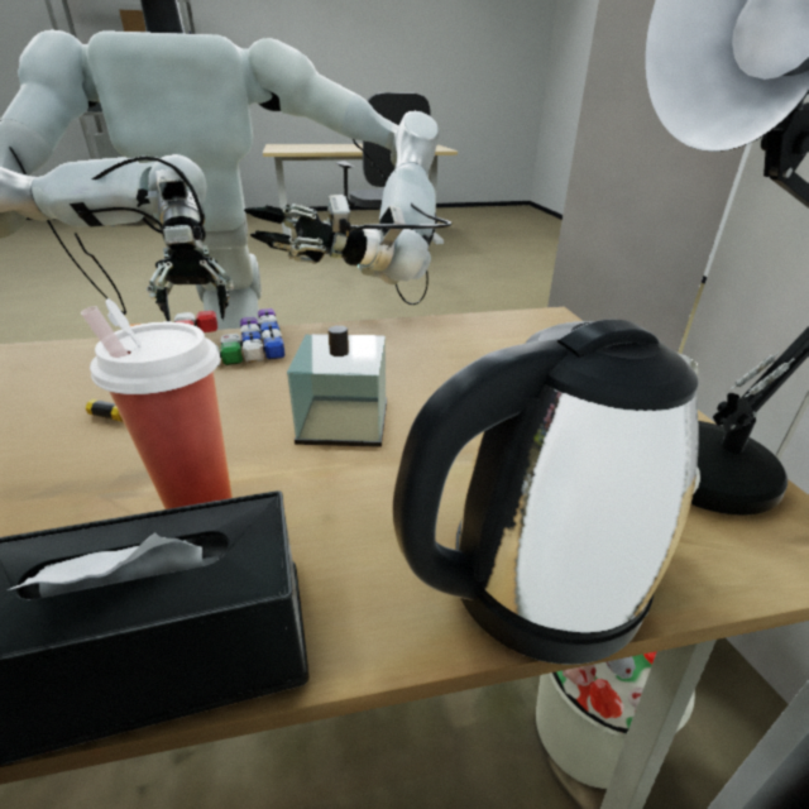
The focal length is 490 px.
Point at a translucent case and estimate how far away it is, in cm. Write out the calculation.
Pixel: (338, 377)
Opposite edges: (336, 326), (336, 446)
Size in the image = 446 - 326 = 120 px
True size ~ 14.0 cm
Depth = focal length * true size / size in the image = 490 * 14.0 / 120 = 57.2 cm
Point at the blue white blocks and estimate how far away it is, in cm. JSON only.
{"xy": [271, 346], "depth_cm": 76.2}
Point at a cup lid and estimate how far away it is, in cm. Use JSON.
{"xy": [163, 344], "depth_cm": 38.4}
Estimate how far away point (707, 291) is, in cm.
119.5
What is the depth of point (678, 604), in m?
0.408
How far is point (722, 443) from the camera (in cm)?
55.0
